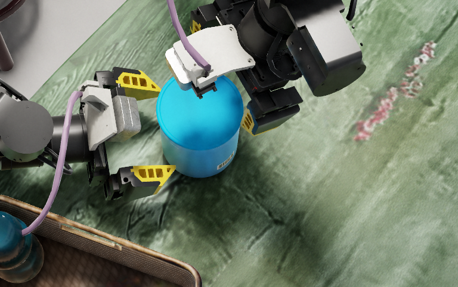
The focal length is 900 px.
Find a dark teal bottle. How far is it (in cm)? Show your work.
Pixel: (27, 269)
Endpoints: (7, 280), (41, 244)
Size in pixels = sqrt((41 - 7)^2 + (280 - 244)^2) = 50 px
Actual size: about 5.6 cm
Distance = focal length * actual size / size in pixels = 900 * 5.6 / 50 = 100.8 cm
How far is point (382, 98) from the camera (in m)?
1.178
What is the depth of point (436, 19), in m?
1.219
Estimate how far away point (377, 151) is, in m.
1.153
